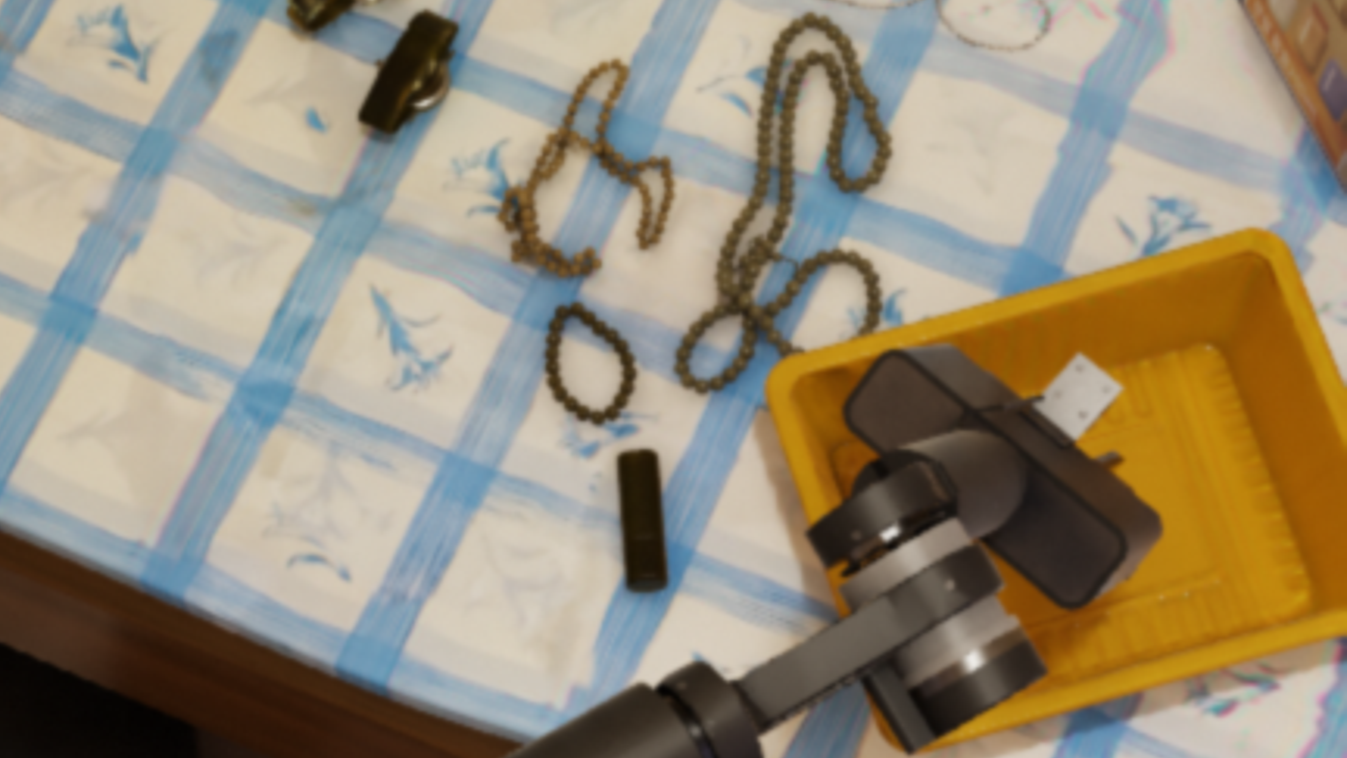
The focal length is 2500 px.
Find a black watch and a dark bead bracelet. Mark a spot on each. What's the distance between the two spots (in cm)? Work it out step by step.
Black watch: pixel (413, 92), depth ~ 139.1 cm
Dark bead bracelet: pixel (562, 310), depth ~ 134.6 cm
Gap across the image ~ 15.3 cm
Depth gap = 139.1 - 134.6 = 4.5 cm
Straight-line distance = sqrt(gap across the image**2 + depth gap**2) = sqrt(15.3**2 + 4.5**2) = 15.9 cm
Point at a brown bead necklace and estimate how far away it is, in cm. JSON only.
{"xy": [519, 191], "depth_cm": 134.8}
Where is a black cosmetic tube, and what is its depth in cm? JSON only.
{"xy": [646, 506], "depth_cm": 129.5}
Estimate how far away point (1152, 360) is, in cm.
132.7
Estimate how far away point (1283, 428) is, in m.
1.286
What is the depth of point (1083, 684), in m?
1.212
